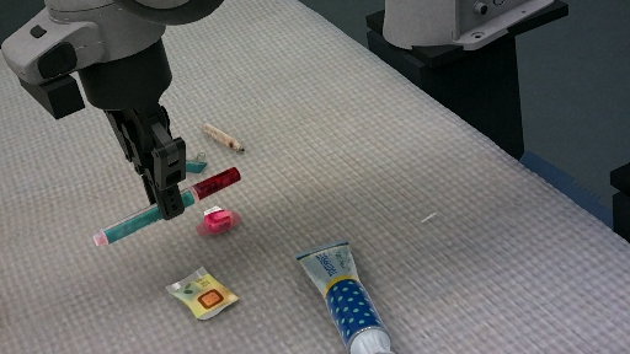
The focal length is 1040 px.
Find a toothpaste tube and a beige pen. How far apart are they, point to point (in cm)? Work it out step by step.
Toothpaste tube: pixel (357, 312), depth ~ 84.5 cm
Beige pen: pixel (228, 139), depth ~ 118.2 cm
Gap in the image plane ~ 20.3 cm
Depth gap = 118.2 - 84.5 = 33.7 cm
Distance = sqrt(gap in the image plane**2 + depth gap**2) = sqrt(20.3**2 + 33.7**2) = 39.3 cm
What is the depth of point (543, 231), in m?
0.95
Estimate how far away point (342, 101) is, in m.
1.23
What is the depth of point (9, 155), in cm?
126.9
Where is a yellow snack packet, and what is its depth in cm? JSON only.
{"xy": [207, 296], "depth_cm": 94.8}
